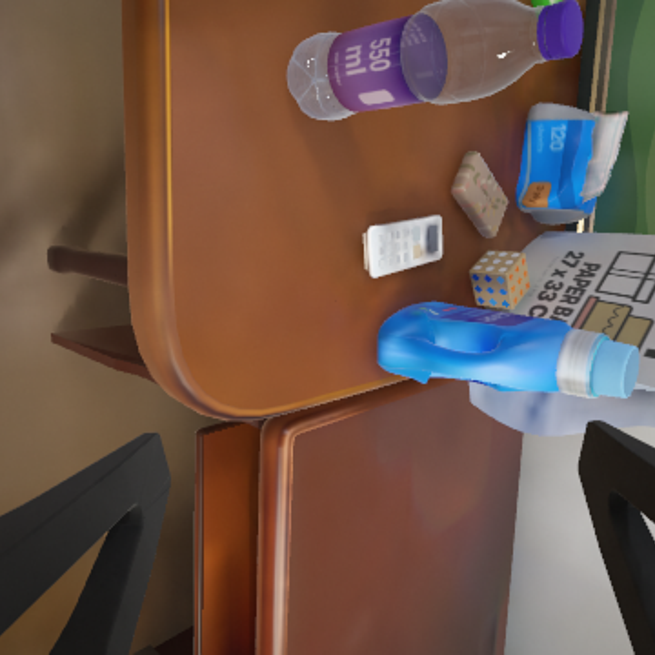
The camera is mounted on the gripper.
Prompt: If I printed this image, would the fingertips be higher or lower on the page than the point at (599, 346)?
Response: lower

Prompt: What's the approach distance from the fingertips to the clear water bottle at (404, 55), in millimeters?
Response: 311 millimeters

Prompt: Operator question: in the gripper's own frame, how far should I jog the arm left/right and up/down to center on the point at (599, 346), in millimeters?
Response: right: 210 millimeters / down: 178 millimeters

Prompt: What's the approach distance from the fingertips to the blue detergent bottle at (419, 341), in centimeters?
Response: 37.5 centimeters

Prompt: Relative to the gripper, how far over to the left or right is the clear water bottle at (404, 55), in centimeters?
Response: right: 2.7 centimeters

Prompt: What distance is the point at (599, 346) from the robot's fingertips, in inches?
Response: 16.9 inches

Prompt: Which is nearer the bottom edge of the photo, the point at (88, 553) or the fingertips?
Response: the point at (88, 553)

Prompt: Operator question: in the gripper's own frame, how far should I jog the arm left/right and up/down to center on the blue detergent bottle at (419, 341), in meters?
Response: right: 0.052 meters / down: 0.198 meters

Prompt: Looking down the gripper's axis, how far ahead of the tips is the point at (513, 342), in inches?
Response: 13.5 inches

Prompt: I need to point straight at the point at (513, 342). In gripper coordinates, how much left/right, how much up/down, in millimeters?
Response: right: 137 millimeters / down: 182 millimeters

